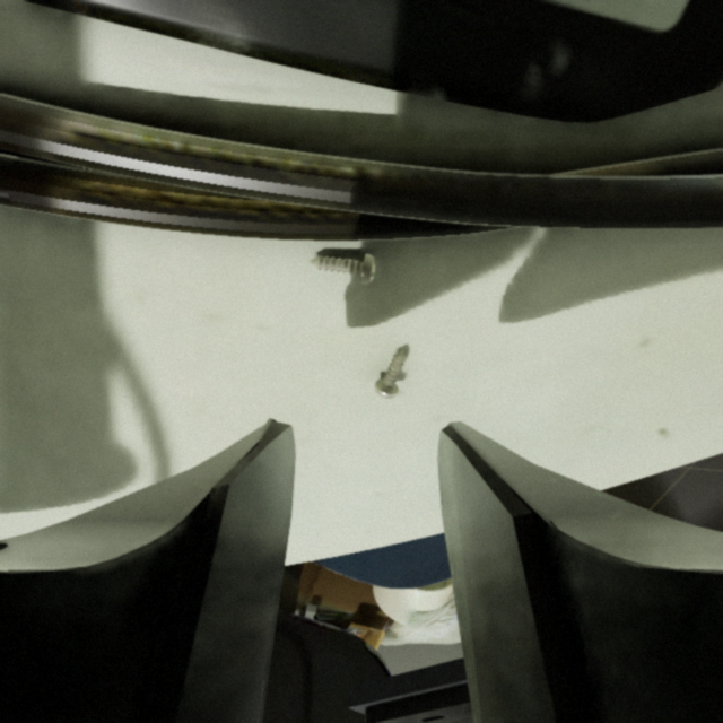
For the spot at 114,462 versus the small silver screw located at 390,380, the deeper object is the spot at 114,462.
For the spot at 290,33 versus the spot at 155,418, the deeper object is the spot at 155,418.
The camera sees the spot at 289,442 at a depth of 11.8 cm.
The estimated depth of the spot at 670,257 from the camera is 13.1 cm.
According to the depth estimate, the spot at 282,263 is 13.0 cm from the camera.
